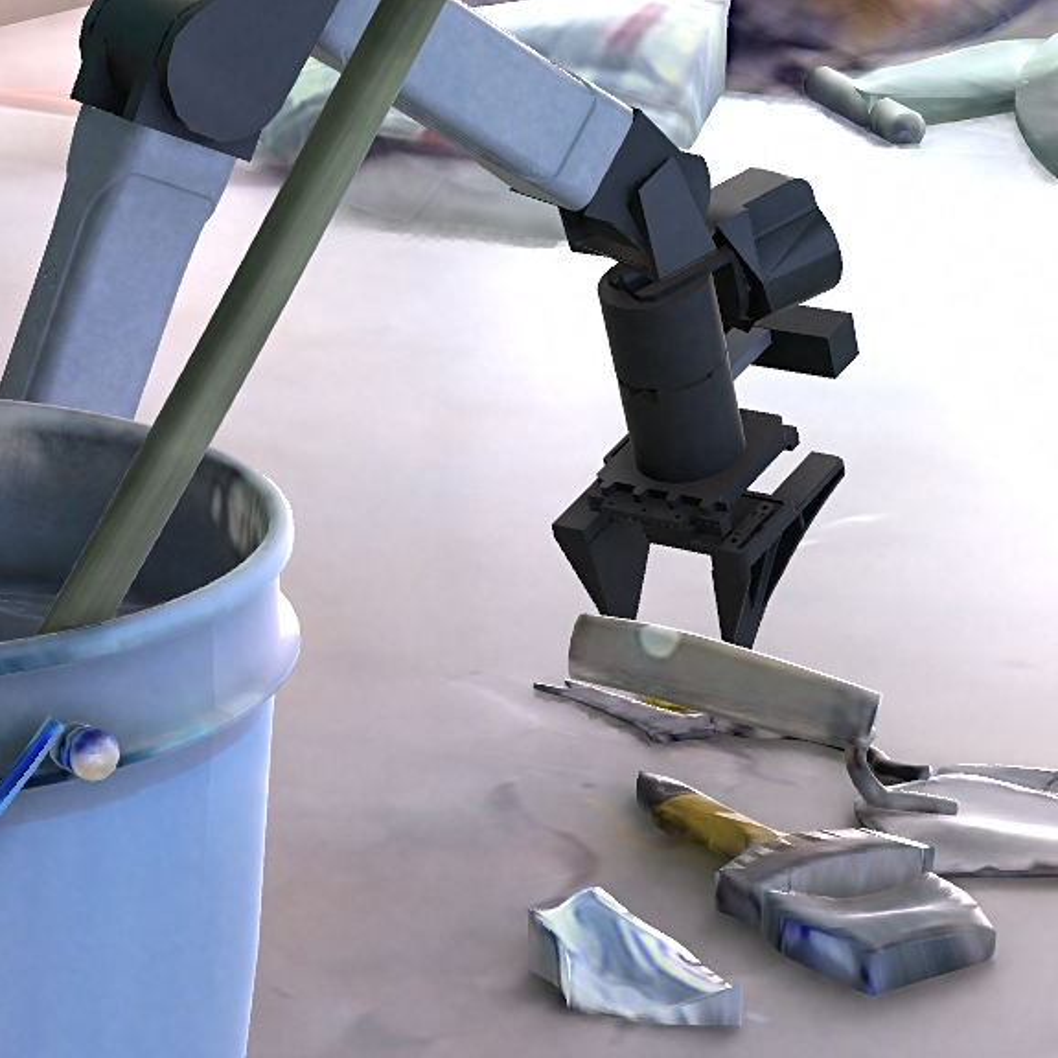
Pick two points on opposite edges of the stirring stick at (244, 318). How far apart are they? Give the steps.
True span ≈ 1.6 cm
Endpoints: (219, 305), (270, 333)
Span in the image = √((270 − 219)² + (333 − 305)²) = 58 px
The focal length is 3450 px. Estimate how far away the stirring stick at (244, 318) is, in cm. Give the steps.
Depth = focal length × true span / span in the image = 3450 × 1.6 / 58 = 95.2 cm
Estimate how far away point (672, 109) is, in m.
3.113
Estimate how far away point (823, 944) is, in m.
1.470
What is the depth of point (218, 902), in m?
1.051
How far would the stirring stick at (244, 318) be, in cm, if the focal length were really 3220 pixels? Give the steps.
Depth = focal length × true span / span in the image = 3220 × 1.6 / 58 = 88.8 cm
